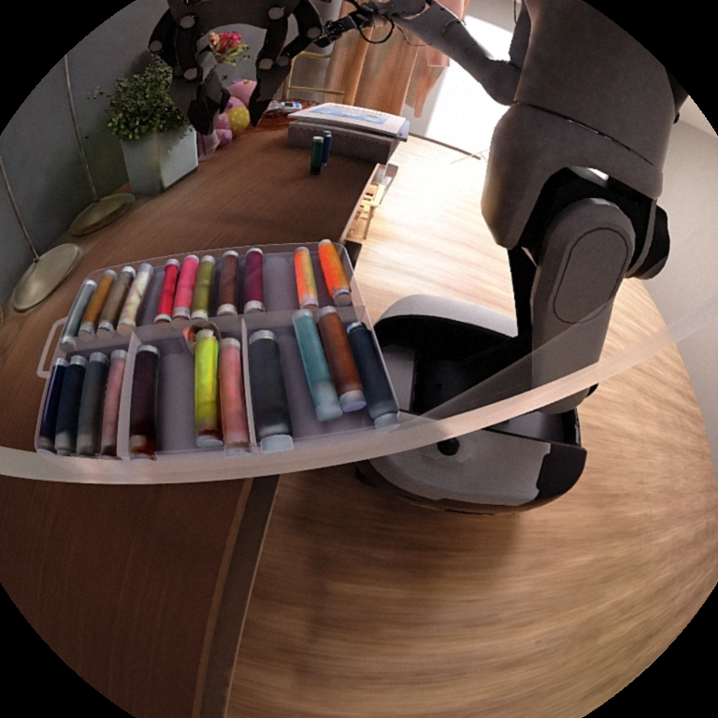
**Question:** Please determine how far apart the rust spool @ [342, 366] and the yellow-green spool @ [206, 374] are.
**Answer:** 7.3cm

**Question:** What's the distance from my viewpoint to the teal spool @ [321, 384]?
**Answer:** 14.9cm

**Question:** Check which of the rust spool @ [342, 366] and the green potted plant @ [164, 144] is farther from the camera.
**Answer:** the green potted plant

**Question:** Give the depth of the metal stand @ [111, 211] relative to the camera.
**Answer:** 25.5cm

**Question:** how far the metal stand @ [111, 211] from the teal spool @ [321, 384]
**Answer:** 39.1cm

**Question:** How far into the scene is the yellow-green spool @ [206, 374], counting from the camera?
**Answer:** 13.8cm

**Question:** Does the camera see the spot at [625, 226] from a shorter distance than the furniture catalogue @ [395, 123]? Reply YES or NO.
**Answer:** YES

**Question:** What's the depth to the spot at [331, 205]?
**Answer:** 33.1cm

